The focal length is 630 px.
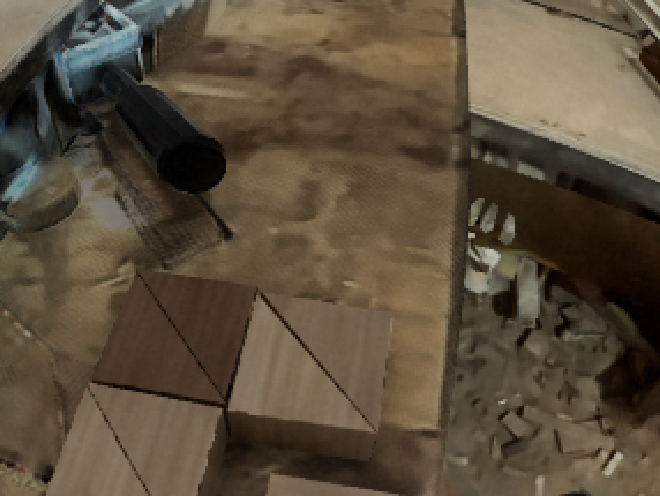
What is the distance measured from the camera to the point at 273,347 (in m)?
0.216

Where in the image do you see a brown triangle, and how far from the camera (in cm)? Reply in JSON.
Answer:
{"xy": [213, 305], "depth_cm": 22.7}

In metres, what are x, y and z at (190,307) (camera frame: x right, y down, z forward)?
(-0.051, 0.022, 0.226)

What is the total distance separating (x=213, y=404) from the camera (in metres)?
0.201

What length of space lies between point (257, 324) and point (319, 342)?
0.024 m

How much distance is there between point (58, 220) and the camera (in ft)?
0.938

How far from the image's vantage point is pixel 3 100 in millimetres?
244

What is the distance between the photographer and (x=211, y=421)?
0.195m

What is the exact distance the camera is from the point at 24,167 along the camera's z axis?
294 millimetres

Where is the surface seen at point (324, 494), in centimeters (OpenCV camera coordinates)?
(-0.1, 7.5, 18.1)

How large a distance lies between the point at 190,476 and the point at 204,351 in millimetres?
47

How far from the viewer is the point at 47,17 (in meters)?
0.270

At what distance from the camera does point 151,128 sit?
24.6 centimetres

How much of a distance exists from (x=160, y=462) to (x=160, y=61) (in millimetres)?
277
